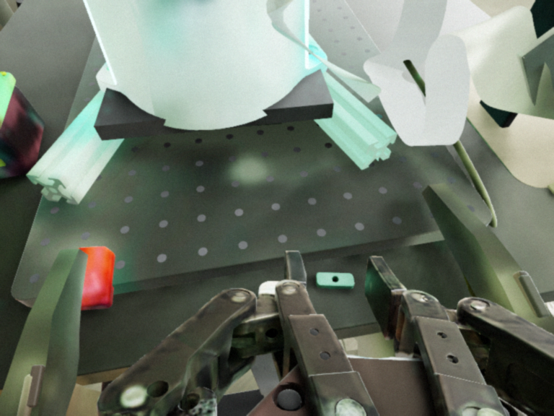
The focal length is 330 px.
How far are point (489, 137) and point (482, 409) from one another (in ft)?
0.895

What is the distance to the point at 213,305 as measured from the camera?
111 mm

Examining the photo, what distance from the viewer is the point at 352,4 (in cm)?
45.1

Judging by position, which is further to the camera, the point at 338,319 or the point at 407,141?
the point at 407,141

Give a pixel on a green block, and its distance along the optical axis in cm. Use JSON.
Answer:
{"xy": [323, 280], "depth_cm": 20.3}

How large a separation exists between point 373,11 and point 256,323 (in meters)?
0.456

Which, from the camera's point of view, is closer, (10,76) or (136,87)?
(136,87)

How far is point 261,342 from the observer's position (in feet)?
0.383

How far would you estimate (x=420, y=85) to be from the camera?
0.853 feet

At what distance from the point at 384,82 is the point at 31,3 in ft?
1.775

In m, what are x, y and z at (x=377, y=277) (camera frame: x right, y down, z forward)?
(0.044, 0.030, 0.145)

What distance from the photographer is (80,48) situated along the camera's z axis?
1.310ft

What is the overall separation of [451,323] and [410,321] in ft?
0.038

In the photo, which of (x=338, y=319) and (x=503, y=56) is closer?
(x=503, y=56)

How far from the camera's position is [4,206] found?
0.827 ft

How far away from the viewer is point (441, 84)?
0.211 metres

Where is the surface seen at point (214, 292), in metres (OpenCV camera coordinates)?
(-0.038, 0.052, 0.205)

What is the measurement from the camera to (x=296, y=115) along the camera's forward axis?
24.3 cm
